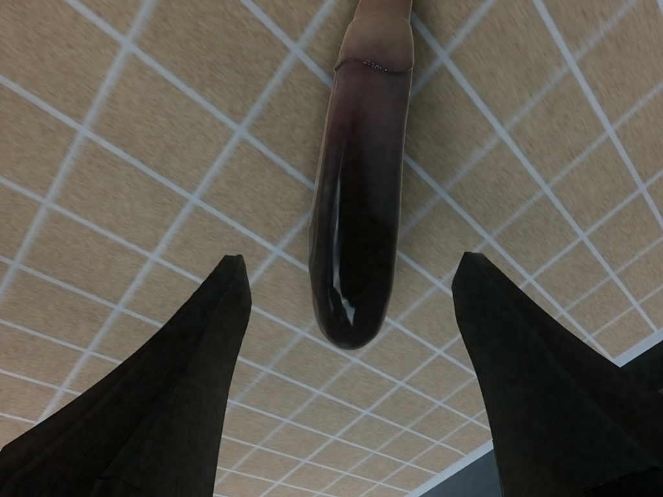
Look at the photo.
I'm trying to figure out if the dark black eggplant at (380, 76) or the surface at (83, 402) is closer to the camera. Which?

The surface at (83, 402).

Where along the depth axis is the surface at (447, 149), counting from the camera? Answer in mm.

152 millimetres.

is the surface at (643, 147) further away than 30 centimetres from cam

Nope

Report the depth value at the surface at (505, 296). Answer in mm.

87 millimetres, roughly.

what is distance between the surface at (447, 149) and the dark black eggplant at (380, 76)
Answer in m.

I get 0.062 metres.

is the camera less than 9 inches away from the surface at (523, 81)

Yep

